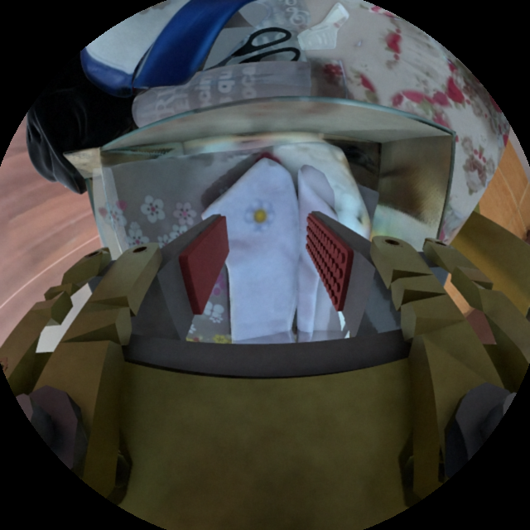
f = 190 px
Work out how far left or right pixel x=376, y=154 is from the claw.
Right: 12cm.
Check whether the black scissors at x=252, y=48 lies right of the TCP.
No.
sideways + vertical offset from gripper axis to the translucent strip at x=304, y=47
Right: 4cm, up: 19cm.
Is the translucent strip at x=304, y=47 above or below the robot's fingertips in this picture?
Above.
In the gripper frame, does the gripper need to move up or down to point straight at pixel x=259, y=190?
Up.
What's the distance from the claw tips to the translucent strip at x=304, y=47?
About 22cm.
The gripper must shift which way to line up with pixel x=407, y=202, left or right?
Right.
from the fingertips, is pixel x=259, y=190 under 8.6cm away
Yes.
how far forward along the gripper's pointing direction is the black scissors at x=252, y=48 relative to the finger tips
About 11cm.
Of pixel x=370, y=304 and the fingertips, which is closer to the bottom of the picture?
Pixel x=370, y=304.
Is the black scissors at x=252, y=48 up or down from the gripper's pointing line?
Up.
